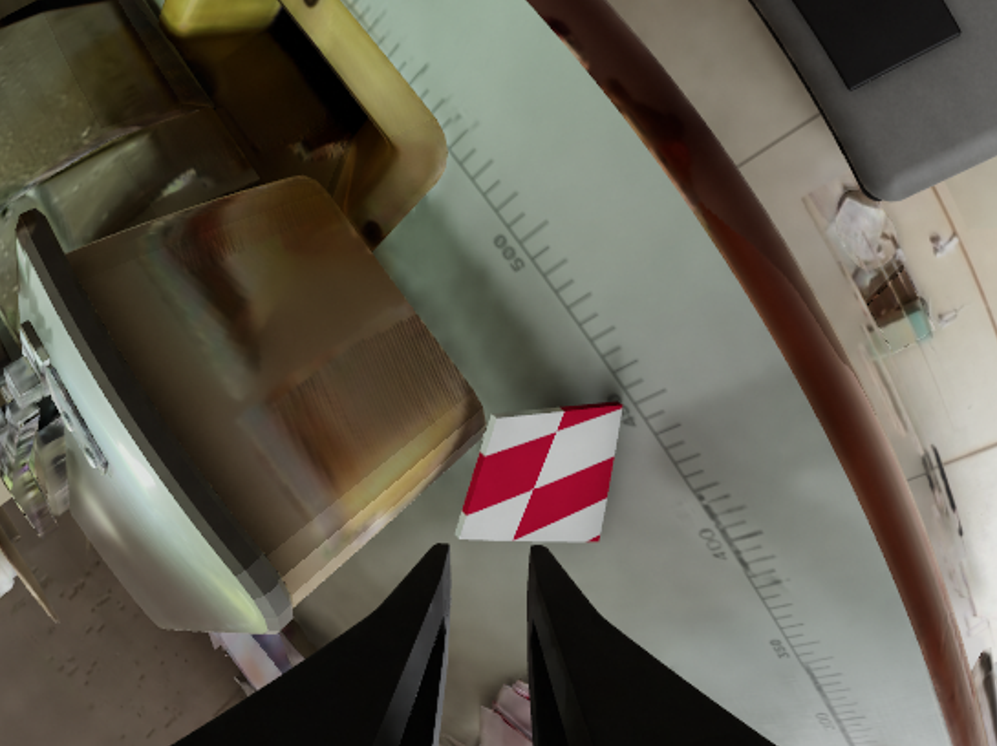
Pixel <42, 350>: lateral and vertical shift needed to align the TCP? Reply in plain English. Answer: Translate 111 mm left and 42 mm up.
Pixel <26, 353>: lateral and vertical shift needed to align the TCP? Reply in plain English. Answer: Translate 122 mm left and 39 mm up.
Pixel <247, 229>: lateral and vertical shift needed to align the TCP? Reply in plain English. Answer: Translate 64 mm left and 61 mm up.
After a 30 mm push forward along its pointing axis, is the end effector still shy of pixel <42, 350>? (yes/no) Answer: No
